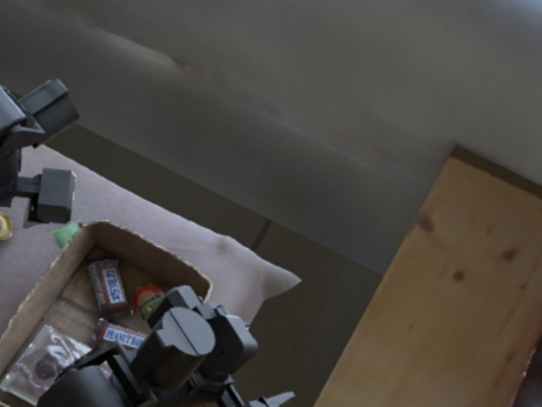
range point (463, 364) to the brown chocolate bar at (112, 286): 0.54 m
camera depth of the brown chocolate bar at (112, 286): 3.50 m
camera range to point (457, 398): 3.78 m
